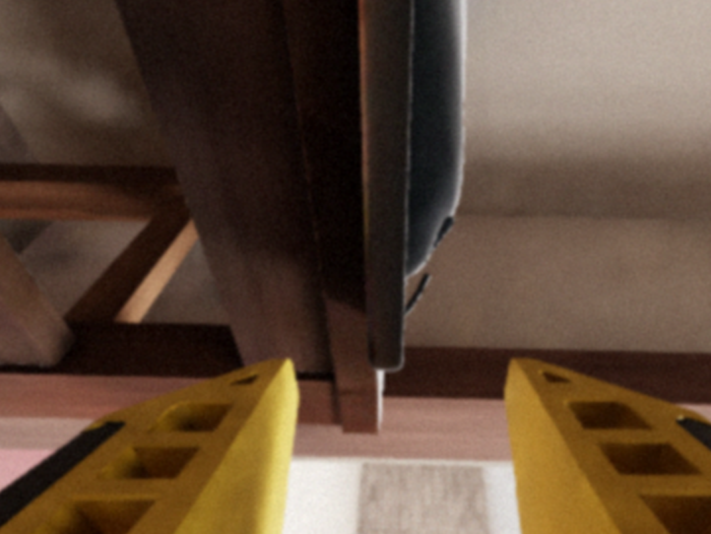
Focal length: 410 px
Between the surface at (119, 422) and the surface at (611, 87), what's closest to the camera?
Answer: The surface at (119, 422)
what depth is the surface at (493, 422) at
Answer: 315mm
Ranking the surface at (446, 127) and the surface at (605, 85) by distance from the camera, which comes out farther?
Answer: The surface at (605, 85)
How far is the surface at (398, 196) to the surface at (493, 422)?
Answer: 270mm
